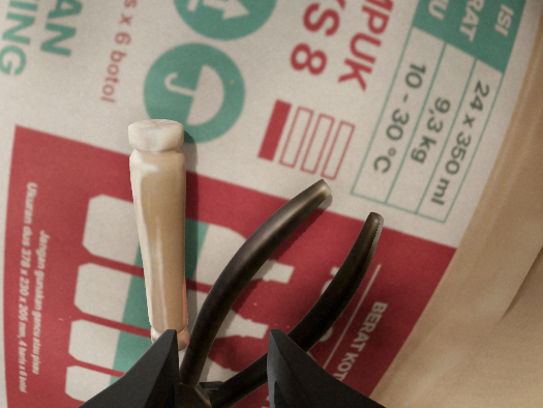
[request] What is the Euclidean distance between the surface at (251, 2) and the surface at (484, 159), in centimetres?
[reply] 10.1
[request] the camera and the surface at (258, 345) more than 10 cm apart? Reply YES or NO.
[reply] YES.
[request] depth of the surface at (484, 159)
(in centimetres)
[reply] 14.5
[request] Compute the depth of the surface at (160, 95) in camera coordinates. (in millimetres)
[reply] 123
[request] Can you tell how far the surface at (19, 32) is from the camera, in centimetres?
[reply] 10.8
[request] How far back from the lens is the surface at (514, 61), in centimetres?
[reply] 13.2
